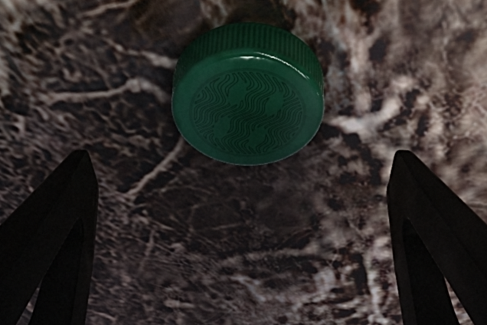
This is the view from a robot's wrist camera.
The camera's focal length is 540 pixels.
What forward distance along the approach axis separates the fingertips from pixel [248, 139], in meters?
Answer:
about 0.020 meters
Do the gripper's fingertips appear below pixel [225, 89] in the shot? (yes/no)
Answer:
yes
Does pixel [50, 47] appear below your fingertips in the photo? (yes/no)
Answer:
no
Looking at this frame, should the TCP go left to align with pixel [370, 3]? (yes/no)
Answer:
no
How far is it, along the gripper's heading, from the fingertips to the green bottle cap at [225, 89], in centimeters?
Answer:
about 2.0 centimeters
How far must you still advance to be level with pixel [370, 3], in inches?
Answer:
about 1.2 inches
